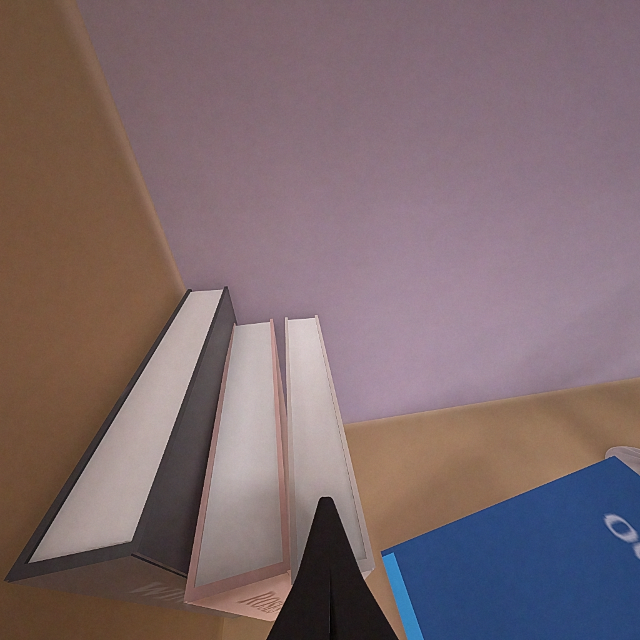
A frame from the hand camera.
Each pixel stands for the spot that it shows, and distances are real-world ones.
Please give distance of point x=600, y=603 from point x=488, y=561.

6.7cm.

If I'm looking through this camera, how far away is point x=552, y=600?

17.3cm.

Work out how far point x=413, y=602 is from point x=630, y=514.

19.7cm.

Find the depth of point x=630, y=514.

19.0cm.

